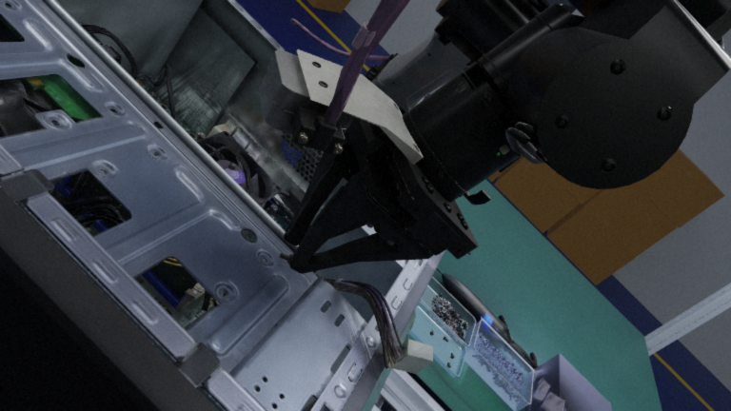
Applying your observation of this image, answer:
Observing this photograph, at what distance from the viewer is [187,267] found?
295 mm

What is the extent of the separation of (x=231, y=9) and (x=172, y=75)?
0.338 feet

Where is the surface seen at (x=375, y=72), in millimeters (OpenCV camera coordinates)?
(14, -179, 741)

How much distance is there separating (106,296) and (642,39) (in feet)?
0.77

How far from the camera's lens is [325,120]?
0.821ft

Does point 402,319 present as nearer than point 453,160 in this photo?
No

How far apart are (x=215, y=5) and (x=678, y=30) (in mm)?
481

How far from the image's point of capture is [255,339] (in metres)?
0.29

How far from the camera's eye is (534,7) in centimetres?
50.1

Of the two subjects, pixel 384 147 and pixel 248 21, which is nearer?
pixel 384 147

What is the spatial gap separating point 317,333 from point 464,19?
0.32 metres

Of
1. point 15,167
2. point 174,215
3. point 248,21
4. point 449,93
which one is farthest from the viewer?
point 248,21

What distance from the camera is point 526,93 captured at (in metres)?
0.22

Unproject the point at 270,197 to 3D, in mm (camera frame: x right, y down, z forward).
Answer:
(-87, -7, 505)

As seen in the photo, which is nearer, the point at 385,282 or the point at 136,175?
the point at 136,175

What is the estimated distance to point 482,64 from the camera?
0.29m

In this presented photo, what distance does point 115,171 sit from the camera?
30.8 cm

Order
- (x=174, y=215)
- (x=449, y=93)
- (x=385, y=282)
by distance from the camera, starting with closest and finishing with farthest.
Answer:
1. (x=449, y=93)
2. (x=174, y=215)
3. (x=385, y=282)

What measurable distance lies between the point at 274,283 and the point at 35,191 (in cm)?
13.5

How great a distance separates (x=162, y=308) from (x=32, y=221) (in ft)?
0.22

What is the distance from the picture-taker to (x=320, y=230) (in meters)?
0.31

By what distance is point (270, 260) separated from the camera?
0.35 metres

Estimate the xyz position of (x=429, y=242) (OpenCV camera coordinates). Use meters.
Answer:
(0.034, 0.019, 0.287)
